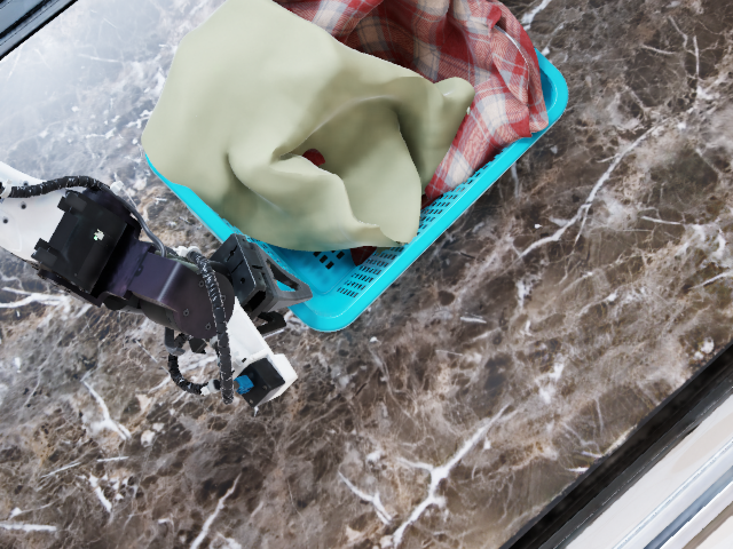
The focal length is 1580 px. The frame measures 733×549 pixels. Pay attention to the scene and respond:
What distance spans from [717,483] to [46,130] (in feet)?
2.573

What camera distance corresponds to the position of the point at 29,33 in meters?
1.616

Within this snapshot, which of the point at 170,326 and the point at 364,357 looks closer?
the point at 170,326

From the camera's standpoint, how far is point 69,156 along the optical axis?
160.0cm

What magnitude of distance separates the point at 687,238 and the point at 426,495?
15.01 inches

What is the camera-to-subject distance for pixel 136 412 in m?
1.565

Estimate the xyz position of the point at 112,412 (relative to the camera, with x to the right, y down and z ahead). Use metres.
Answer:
(-0.251, 0.136, 1.563)

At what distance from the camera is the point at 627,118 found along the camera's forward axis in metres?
1.655

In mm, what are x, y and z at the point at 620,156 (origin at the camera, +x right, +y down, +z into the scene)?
(264, -123, 1648)

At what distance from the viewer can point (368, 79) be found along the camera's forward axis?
4.818 feet

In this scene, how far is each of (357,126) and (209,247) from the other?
0.655 feet

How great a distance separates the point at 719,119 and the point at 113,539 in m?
0.758

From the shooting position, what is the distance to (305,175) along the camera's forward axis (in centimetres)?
148.1

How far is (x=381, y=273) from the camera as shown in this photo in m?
1.501

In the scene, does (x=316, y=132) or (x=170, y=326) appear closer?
(x=170, y=326)

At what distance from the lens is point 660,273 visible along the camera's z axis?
1.631 m

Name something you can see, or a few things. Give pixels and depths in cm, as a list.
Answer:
- olive green cloth (293, 84): 145.8 cm
- teal plastic basket (324, 286): 159.6 cm

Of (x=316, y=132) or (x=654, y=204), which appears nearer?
(x=316, y=132)
